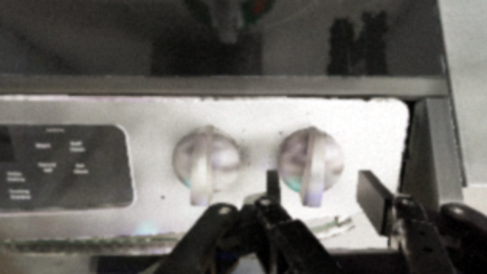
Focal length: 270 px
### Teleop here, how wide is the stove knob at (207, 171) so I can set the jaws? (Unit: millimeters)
Approximately 51 mm.

